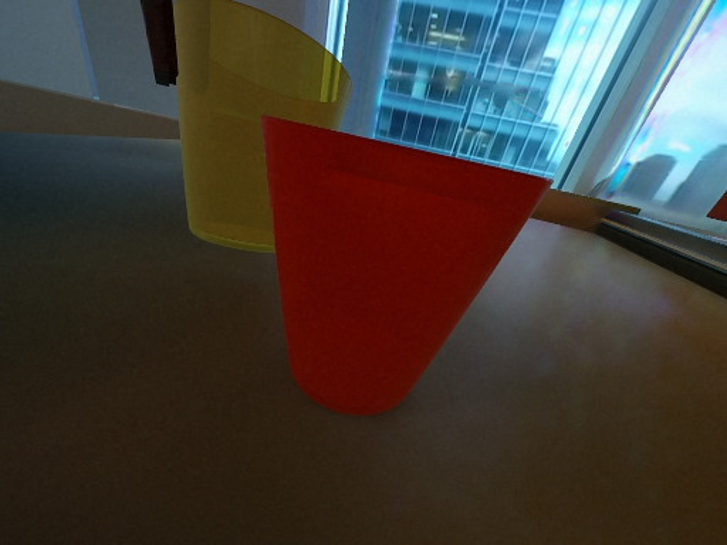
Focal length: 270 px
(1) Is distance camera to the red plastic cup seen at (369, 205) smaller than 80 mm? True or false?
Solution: true
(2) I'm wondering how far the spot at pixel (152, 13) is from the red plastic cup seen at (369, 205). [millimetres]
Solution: 116 mm
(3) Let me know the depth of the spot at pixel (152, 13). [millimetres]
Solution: 93 mm
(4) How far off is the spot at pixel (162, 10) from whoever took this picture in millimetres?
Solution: 95 mm
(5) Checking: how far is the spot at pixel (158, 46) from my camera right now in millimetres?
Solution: 96 mm
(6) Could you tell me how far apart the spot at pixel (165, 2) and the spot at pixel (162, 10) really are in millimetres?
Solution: 3 mm
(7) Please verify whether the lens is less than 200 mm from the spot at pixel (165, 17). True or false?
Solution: true
